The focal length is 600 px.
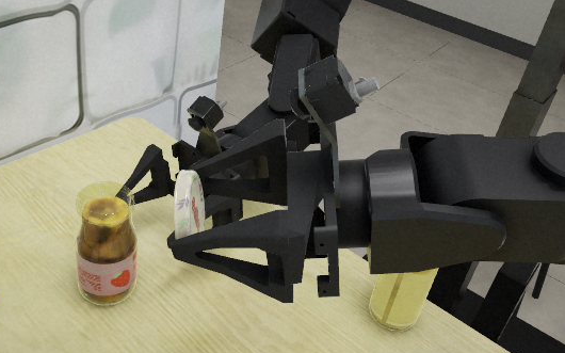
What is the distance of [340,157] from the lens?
7.687 ft

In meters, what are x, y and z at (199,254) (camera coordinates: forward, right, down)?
(0.373, -0.051, 0.048)

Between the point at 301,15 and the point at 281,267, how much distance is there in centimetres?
53.4

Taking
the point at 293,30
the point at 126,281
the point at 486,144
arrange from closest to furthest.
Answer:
the point at 486,144 → the point at 126,281 → the point at 293,30

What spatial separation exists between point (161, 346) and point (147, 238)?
0.531 feet

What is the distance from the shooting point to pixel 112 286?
61.9 cm

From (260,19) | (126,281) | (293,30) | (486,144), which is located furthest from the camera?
(260,19)

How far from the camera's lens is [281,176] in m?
0.416

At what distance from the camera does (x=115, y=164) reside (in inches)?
33.19

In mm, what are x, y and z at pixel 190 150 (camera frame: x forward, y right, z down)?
(687, -105, -29)

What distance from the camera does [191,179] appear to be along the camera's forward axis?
38.0cm

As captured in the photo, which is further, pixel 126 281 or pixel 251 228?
pixel 126 281

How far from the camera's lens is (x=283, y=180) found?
41.9 cm

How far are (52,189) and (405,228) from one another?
1.864 feet

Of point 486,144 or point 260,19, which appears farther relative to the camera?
point 260,19

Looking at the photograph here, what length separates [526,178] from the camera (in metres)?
0.358

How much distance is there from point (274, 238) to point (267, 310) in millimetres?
357

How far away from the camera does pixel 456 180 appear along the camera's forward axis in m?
0.357

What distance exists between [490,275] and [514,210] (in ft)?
5.502

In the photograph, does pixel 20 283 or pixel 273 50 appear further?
pixel 273 50

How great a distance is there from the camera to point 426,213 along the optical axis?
342 millimetres

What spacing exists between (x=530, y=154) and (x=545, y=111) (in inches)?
24.37

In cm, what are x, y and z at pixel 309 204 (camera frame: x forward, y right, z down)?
(35.1, 1.6, 1.6)
